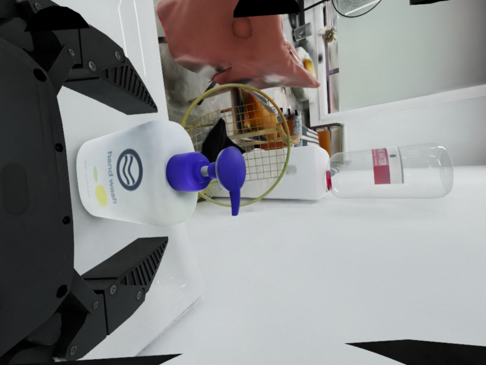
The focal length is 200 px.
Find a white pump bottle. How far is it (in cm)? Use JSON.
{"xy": [109, 183], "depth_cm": 18.5}
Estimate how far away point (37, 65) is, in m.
0.061
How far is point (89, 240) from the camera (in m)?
0.241
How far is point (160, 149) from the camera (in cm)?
15.2
